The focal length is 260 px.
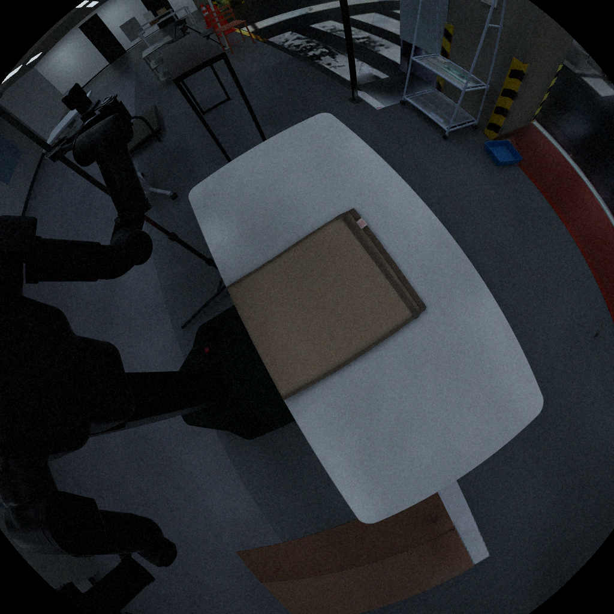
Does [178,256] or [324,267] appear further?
[178,256]

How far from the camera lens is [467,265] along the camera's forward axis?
58.3 cm

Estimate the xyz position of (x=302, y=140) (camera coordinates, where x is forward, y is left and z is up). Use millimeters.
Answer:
(755, 15, 562)

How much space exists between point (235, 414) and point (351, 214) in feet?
3.197

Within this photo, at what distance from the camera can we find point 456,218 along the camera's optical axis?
4.593ft

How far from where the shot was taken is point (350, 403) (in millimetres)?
583

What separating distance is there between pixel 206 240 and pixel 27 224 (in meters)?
0.532

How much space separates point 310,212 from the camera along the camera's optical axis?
2.275ft

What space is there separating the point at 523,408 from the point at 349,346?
0.513 metres

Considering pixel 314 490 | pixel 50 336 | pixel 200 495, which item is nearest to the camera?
pixel 50 336

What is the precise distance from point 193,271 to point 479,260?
6.072 feet

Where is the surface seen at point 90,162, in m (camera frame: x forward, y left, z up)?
(0.354, 0.453, 0.302)

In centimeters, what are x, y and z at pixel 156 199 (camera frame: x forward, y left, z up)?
(191.4, 133.7, 94.9)

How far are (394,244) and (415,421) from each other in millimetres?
444

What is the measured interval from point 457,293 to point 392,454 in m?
0.426

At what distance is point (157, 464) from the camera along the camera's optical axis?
4.721 feet

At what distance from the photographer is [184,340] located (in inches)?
61.93

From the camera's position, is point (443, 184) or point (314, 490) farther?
point (443, 184)

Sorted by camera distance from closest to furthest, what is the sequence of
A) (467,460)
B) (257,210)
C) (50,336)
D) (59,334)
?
1. (50,336)
2. (59,334)
3. (467,460)
4. (257,210)

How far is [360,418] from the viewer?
571mm

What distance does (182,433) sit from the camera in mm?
1452

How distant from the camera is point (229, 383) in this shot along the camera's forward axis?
114.0cm

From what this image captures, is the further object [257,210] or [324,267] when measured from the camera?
[257,210]
